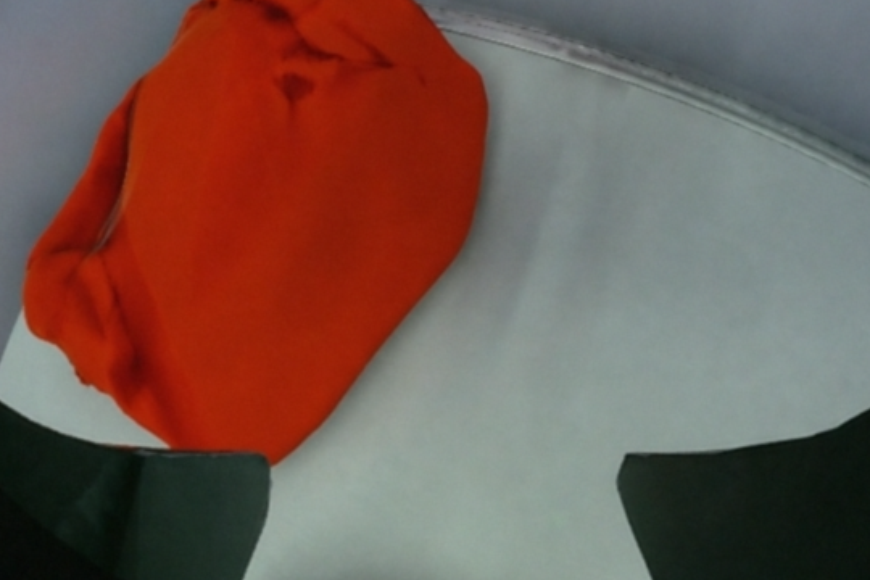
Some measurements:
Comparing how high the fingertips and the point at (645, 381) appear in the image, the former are lower.
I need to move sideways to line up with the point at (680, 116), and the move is 0.14 m to the right.
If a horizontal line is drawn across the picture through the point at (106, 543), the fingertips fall above it.
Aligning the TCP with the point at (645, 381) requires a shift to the right.
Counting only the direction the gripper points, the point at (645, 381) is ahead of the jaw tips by 0.10 m.
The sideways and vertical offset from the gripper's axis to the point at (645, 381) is 0.10 m to the right and 0.05 m down.
